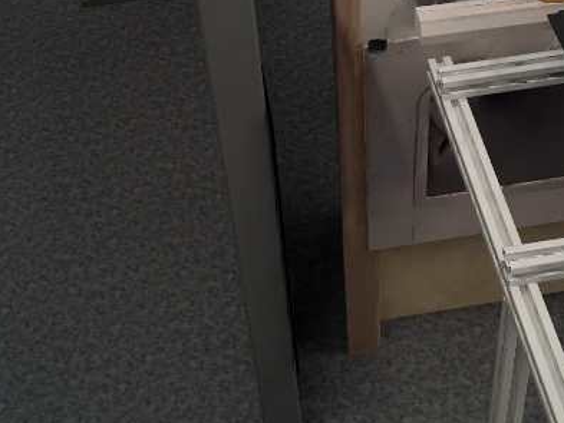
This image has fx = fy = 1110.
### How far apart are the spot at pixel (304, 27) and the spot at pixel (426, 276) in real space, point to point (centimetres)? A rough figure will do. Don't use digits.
sixty-seven centimetres

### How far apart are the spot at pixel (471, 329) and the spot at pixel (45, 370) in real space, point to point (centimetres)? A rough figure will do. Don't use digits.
fifty-eight centimetres

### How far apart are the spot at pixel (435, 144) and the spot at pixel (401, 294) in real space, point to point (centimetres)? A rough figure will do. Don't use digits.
thirty-three centimetres

